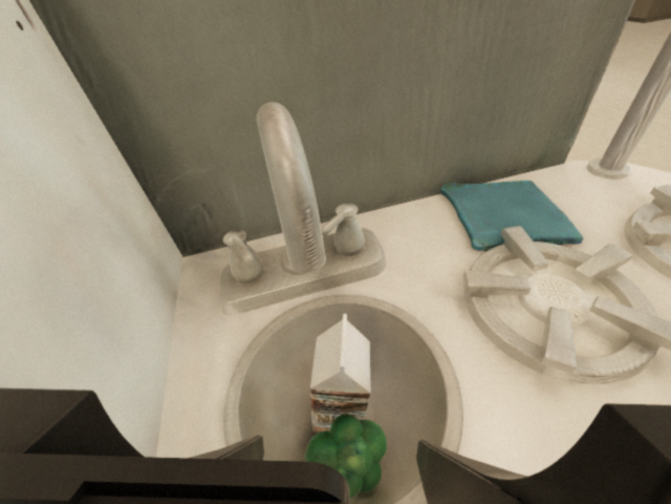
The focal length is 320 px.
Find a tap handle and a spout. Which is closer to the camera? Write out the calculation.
Tap handle: at (242, 253), depth ~ 23.9 cm
Spout: at (304, 207), depth ~ 15.0 cm
Depths: 15.0 < 23.9
Answer: spout
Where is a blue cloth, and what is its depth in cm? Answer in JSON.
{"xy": [485, 205], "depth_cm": 33.7}
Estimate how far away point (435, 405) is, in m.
0.219
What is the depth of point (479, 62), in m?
0.286
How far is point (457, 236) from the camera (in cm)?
31.6
